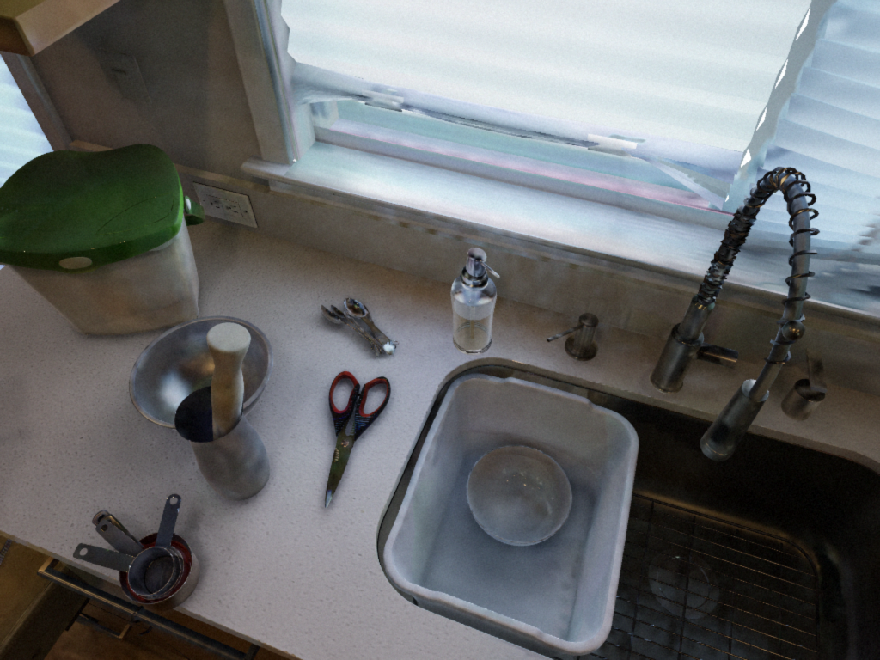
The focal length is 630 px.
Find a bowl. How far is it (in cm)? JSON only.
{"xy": [504, 491], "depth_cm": 107.7}
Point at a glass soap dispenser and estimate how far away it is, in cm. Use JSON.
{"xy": [471, 290], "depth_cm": 90.2}
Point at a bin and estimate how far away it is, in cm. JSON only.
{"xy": [131, 225], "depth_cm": 87.1}
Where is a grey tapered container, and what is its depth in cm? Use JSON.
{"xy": [231, 464], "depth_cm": 77.3}
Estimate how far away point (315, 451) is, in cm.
89.0
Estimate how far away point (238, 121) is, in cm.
102.3
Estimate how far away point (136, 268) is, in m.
0.907
